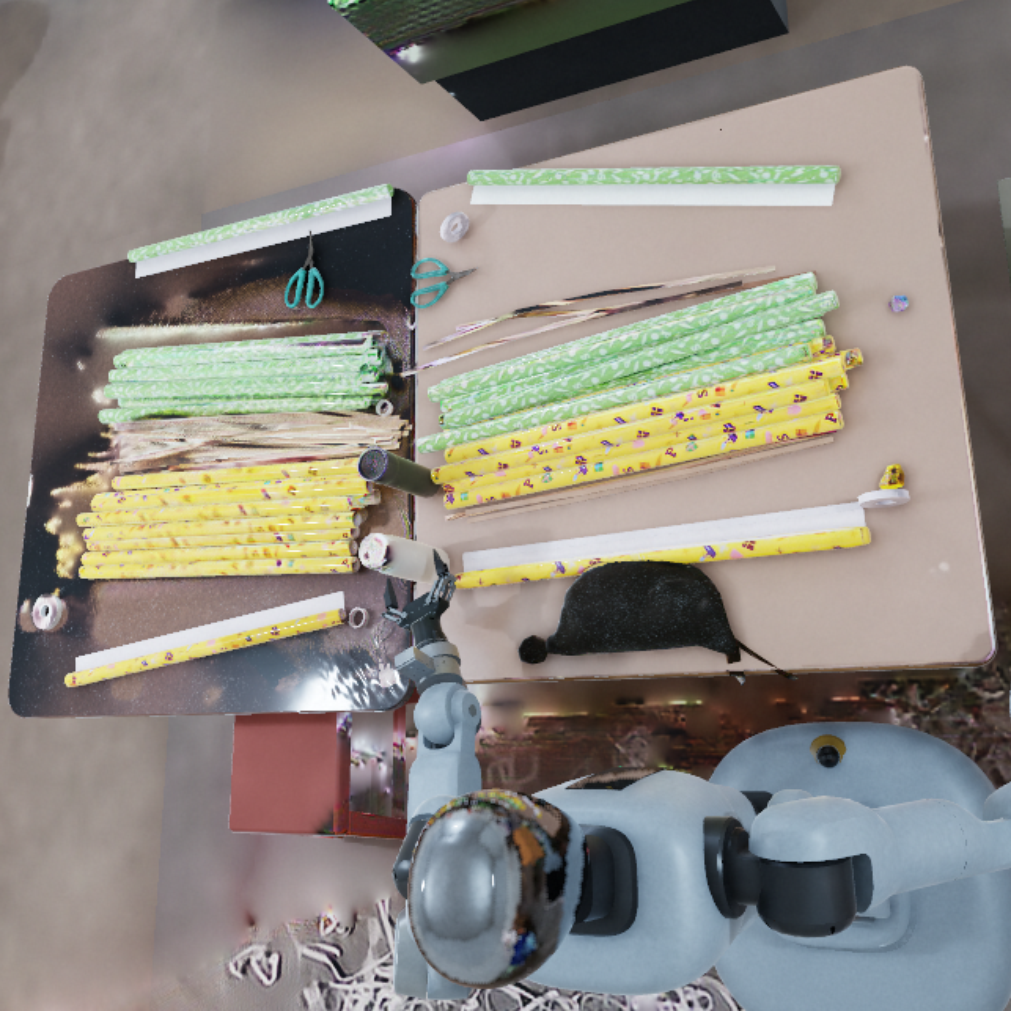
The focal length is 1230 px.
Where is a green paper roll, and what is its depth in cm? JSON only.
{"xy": [527, 189], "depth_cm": 229.2}
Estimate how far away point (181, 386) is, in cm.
255.1
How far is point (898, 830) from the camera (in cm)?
130.5
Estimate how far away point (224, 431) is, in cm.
251.3
